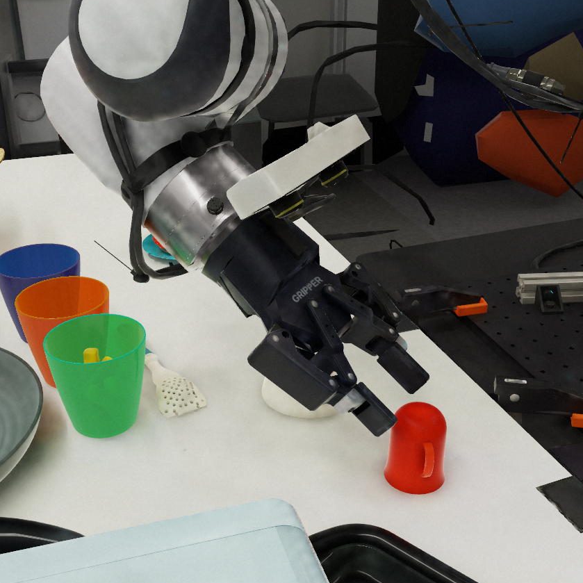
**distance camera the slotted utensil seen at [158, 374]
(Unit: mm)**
716 mm

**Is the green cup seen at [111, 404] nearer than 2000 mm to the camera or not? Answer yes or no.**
yes

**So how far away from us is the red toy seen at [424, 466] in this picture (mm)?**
581 mm

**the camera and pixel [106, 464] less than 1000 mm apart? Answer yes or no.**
yes

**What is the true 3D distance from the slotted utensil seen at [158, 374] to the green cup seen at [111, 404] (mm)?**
92 mm

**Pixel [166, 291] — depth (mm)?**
881 mm

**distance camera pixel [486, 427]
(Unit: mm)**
662 mm

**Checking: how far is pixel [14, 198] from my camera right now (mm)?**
1135 mm

